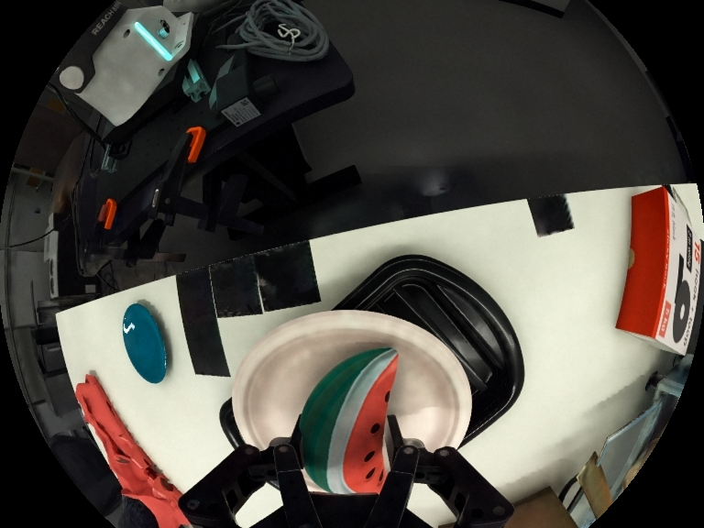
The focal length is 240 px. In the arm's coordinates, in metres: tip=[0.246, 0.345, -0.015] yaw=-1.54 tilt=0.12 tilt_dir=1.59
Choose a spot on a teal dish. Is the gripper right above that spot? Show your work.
Teal dish: at (144, 358)
Going straight down, the gripper lands at: (348, 420)
Gap right in the image ≈ -0.260 m
Gap up in the image ≈ -0.003 m
Image right, in the arm's axes = (cos(yaw), sin(yaw)) = (cos(-1.54), sin(-1.54)) = (0.031, -1.000)
Image up, in the arm's axes = (-sin(yaw), cos(yaw)) = (1.000, 0.031)
Move = gap right × image right + gap up × image up = -0.260 × (0.031, -1.000) + (-0.003) × (1.000, 0.031) = (-0.011, 0.260) m
Target = tip + move = (0.246, 0.345) + (-0.011, 0.260) = (0.235, 0.605) m
Distance to move = √((-0.011)² + 0.260²) = 0.260 m
Lined up (within 0.02 m)? 0.260 ≥ 0.02, so no
